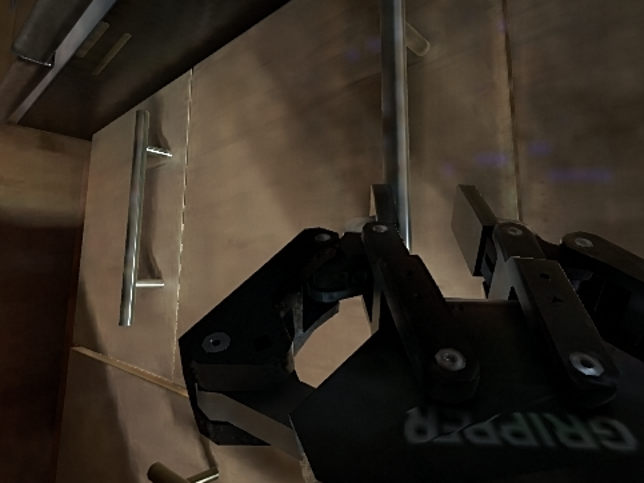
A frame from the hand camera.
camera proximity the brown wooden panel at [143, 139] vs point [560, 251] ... point [560, 251]
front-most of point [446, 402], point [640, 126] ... point [446, 402]
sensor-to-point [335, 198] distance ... 23.8 cm
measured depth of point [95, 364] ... 49.2 cm
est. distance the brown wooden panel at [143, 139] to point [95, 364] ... 28.8 cm
